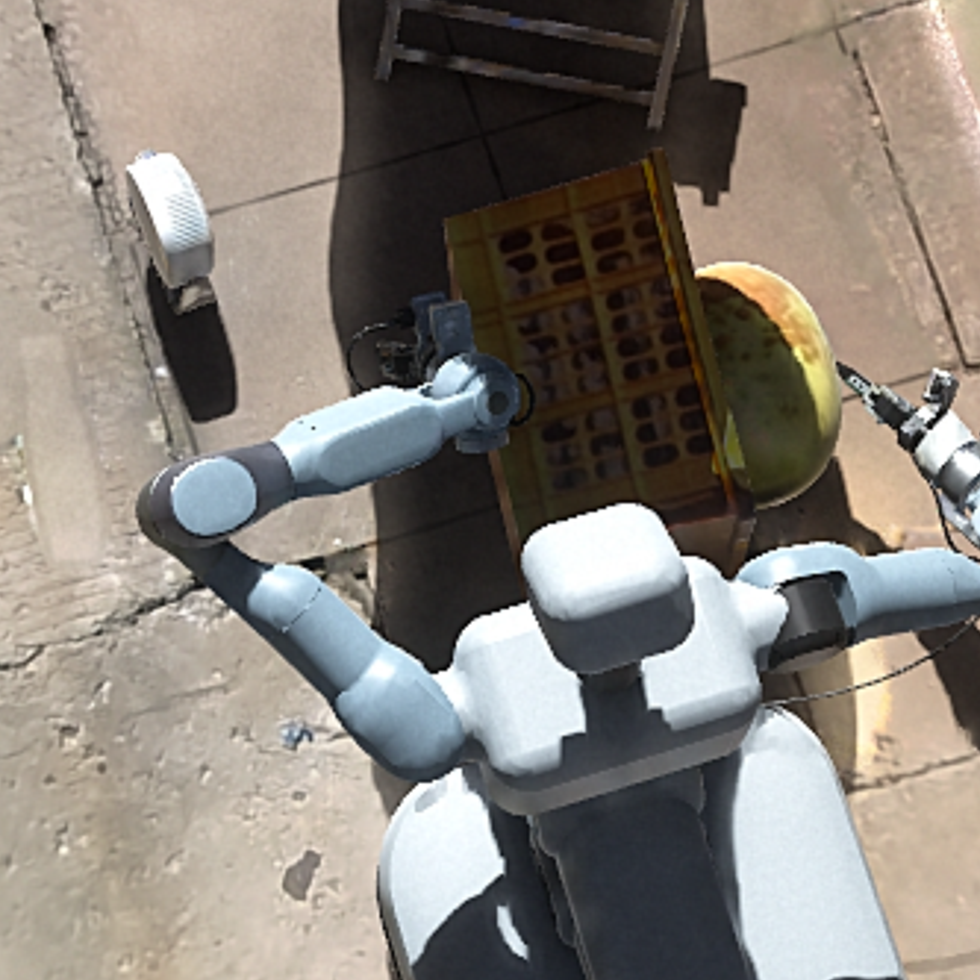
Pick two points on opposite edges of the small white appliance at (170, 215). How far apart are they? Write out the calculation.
Actual span ≈ 21.6 cm
Edges: (144, 150), (207, 302)
Span in pixels = √((207 − 144)² + (302 − 150)²) = 165 px
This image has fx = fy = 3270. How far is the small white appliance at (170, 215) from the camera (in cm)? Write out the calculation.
Distance = focal length × actual span ÷ span in pixels = 3270 × 21.6 ÷ 165 = 428.1 cm
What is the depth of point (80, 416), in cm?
434.6
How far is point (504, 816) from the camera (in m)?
3.962
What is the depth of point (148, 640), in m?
4.284
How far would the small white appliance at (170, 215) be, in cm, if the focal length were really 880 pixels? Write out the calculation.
Distance = focal length × actual span ÷ span in pixels = 880 × 21.6 ÷ 165 = 115.2 cm
